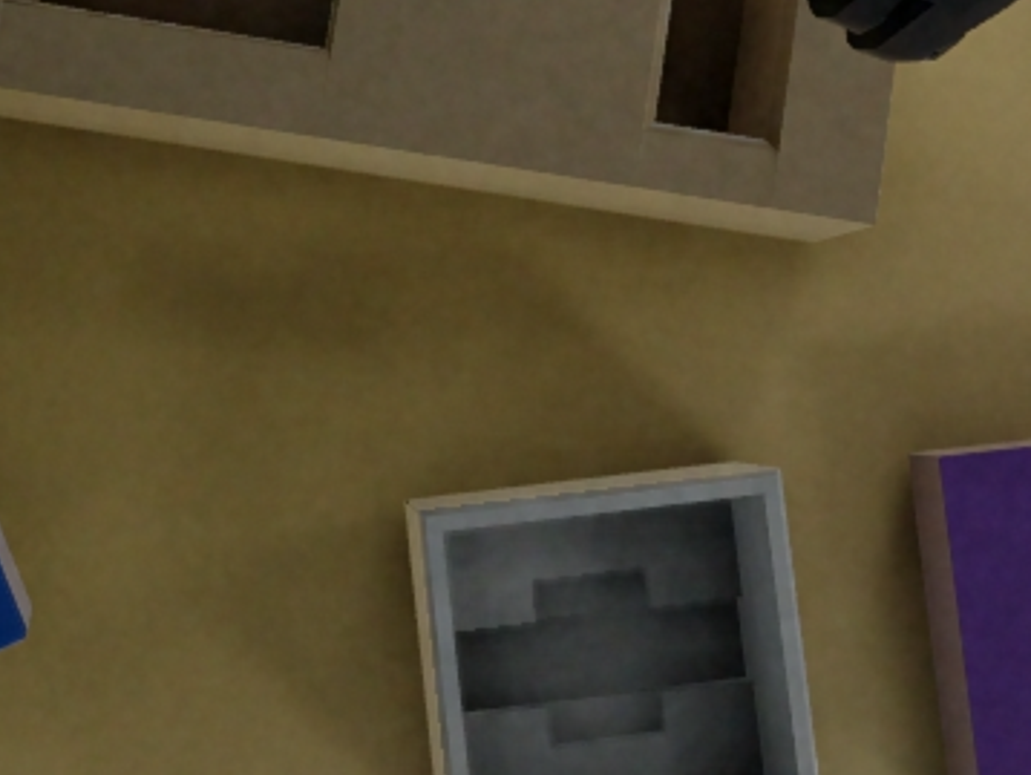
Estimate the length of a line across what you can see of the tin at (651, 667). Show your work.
Real size ≈ 5.9 cm
Endpoints: (426, 694), (803, 650)
Size in the image = √((803 − 426)² + (694 − 650)²) = 380 px
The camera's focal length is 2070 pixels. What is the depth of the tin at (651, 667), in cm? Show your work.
Depth = focal length × real size ÷ size in the image = 2070 × 5.9 ÷ 380 = 32.1 cm
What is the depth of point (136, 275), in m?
0.36
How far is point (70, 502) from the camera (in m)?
0.35
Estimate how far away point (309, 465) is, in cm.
35.5
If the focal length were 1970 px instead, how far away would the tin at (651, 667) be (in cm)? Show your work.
Depth = focal length × real size ÷ size in the image = 1970 × 5.9 ÷ 380 = 30.6 cm
